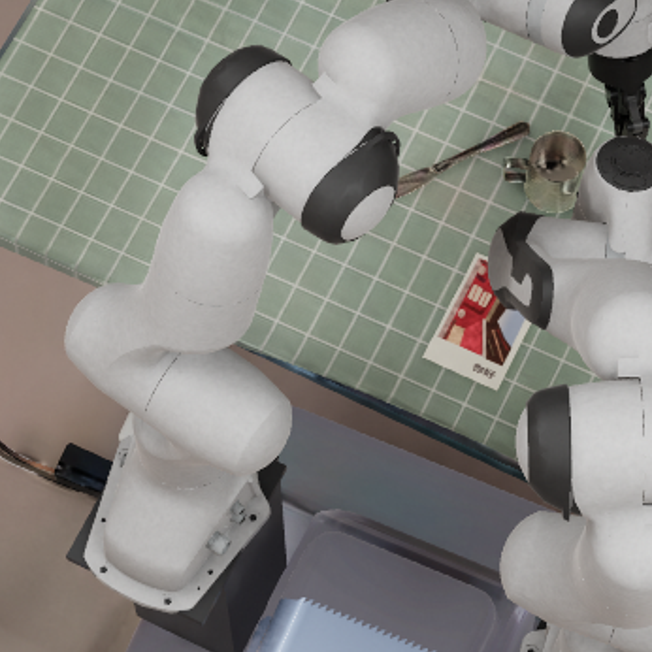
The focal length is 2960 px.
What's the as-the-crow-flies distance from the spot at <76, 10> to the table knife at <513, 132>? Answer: 0.55 metres
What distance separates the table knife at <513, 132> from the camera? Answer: 3.47 metres
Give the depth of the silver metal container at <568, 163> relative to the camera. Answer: 3.45 metres
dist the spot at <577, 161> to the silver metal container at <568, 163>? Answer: 0.03 metres
